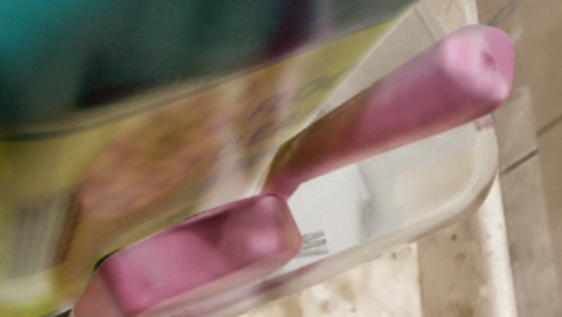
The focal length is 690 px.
Seen from the camera, the pink brush handle seen at column 335, row 140 lies at a depth of 19.0 cm.
Straight-line distance, the spot at pixel column 535, row 23 to the pink brush handle seen at column 335, row 140: 21.4 cm.
Of the spot at pixel column 364, row 132 and the spot at pixel column 322, row 265, the more distant from the viewpoint is the spot at pixel column 322, row 265.
